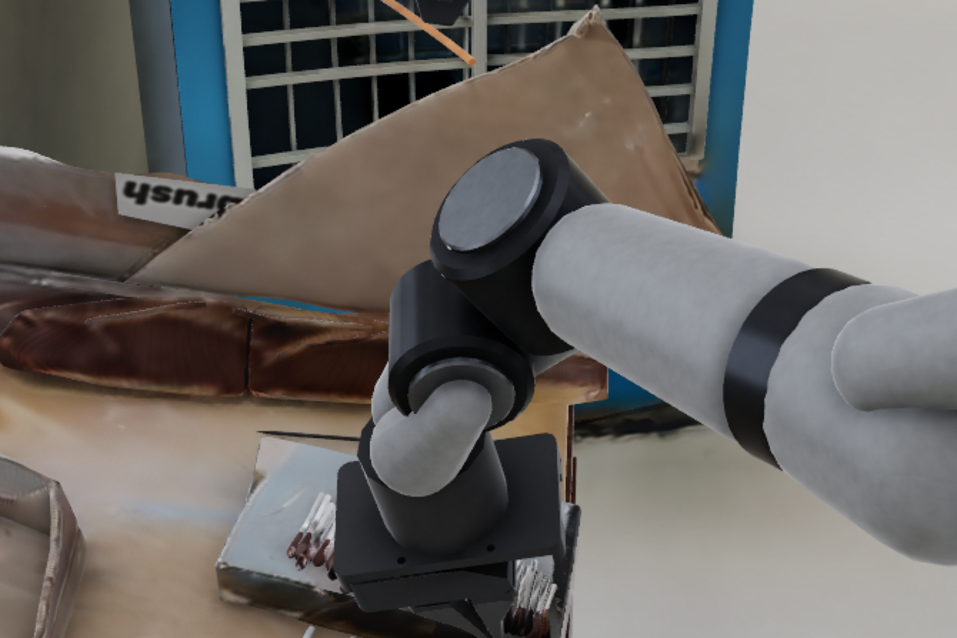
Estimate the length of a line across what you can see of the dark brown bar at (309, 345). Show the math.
True size ~ 5.6 cm
Opposite edges: (306, 400), (312, 311)
Apparent size = sqrt((312 - 306)**2 + (400 - 311)**2) = 89 px
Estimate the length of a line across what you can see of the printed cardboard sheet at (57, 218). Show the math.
True size ~ 6.9 cm
Opposite edges: (53, 270), (62, 162)
Apparent size = sqrt((62 - 53)**2 + (270 - 162)**2) = 108 px
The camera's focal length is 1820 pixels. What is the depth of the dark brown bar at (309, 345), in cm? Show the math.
Depth = focal length * true size / apparent size = 1820 * 5.6 / 89 = 114.5 cm
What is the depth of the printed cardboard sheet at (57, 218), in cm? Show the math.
Depth = focal length * true size / apparent size = 1820 * 6.9 / 108 = 116.3 cm
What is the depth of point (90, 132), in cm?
255.3
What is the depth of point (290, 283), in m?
1.156
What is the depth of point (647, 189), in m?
1.120
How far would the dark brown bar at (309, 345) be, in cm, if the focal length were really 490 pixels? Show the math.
Depth = focal length * true size / apparent size = 490 * 5.6 / 89 = 30.8 cm
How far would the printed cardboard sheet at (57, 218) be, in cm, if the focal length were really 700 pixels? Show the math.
Depth = focal length * true size / apparent size = 700 * 6.9 / 108 = 44.7 cm
